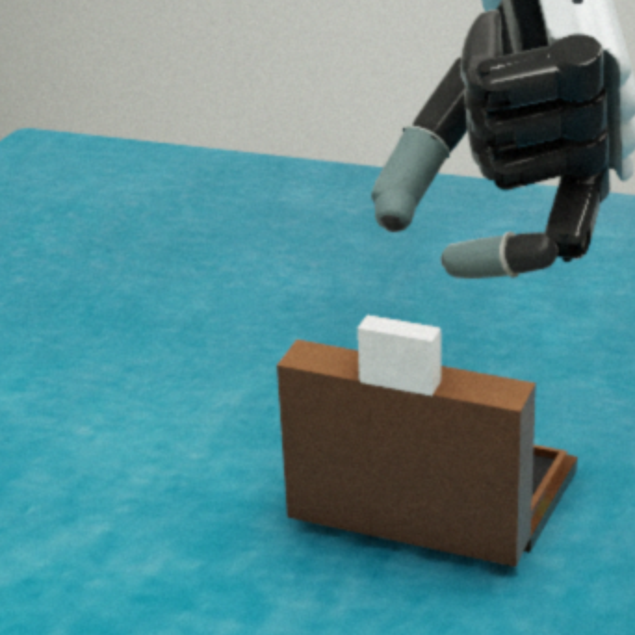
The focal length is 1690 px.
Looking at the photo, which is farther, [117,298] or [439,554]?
[117,298]

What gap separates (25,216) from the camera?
3.436 feet

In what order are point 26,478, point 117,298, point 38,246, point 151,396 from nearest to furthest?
point 26,478
point 151,396
point 117,298
point 38,246

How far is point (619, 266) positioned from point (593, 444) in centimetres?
23.0

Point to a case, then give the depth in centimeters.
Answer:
[429,470], 66.2 centimeters

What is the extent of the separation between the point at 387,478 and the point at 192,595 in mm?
90

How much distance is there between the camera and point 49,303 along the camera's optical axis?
0.924m

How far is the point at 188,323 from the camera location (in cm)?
90.1

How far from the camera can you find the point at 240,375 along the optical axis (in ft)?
2.766

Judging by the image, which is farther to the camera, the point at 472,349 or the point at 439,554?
the point at 472,349

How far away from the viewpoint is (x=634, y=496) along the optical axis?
73.5 centimetres

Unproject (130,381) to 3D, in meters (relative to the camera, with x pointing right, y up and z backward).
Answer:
(-0.092, -0.032, -0.836)

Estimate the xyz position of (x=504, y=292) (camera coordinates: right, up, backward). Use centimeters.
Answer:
(10.5, 1.4, -94.7)

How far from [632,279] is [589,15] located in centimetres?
35.9

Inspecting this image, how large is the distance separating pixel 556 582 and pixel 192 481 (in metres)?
0.171

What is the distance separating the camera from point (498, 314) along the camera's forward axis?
91.8 centimetres

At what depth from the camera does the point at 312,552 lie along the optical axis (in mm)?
690

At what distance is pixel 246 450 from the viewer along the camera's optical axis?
2.529ft
